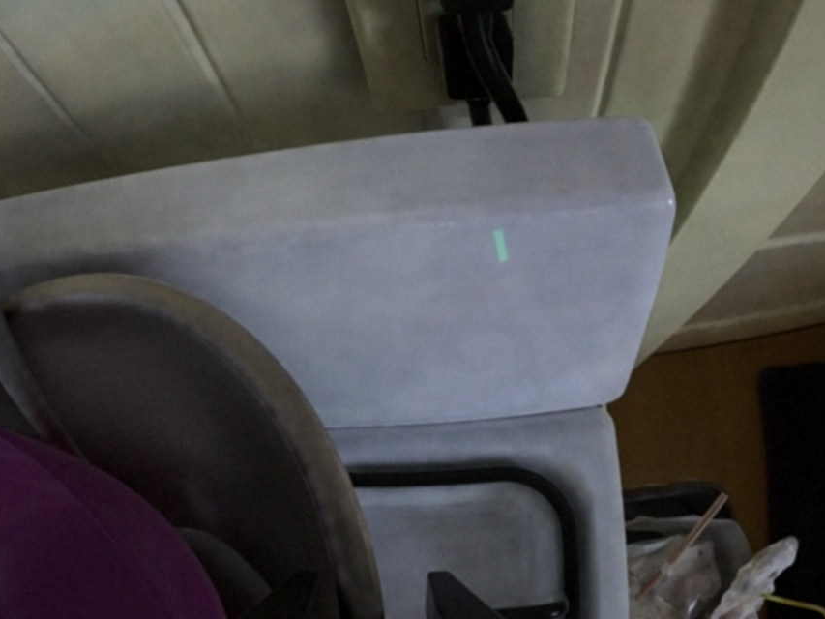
Which one's closer to my fingers, the black stove grate or the used tissue strip? Use a full sentence.
Answer: Of the black stove grate and the used tissue strip, the fingers are closer to the black stove grate.
Operator question: is the crumpled tissue near (x=649, y=613) to the gripper's left in this view?
Answer: no
How far ahead along the tool axis is the crumpled tissue near (x=649, y=613) from the TCP? Use a full sentence.
Answer: Counting only the direction the gripper points, the crumpled tissue near (x=649, y=613) is ahead of the jaw tips by 23.2 cm.
What horizontal-and-vertical displacement aligns the gripper with the surface at (x=447, y=373)? Use a full sentence.
Answer: Before approaching the surface at (x=447, y=373), the arm must first move 2.4 cm right and 2.6 cm up.
What's the distance between the gripper's fingertips and the surface at (x=104, y=345)? Tell me briefly.
Answer: The surface at (x=104, y=345) lies roughly 11.4 cm from the fingertips.
How much more must the gripper move forward for its fingers to be level with the surface at (x=447, y=373)? Use a full sentence.
Answer: Along the tool axis, the surface at (x=447, y=373) sits beyond the tool tip by 8.6 cm.
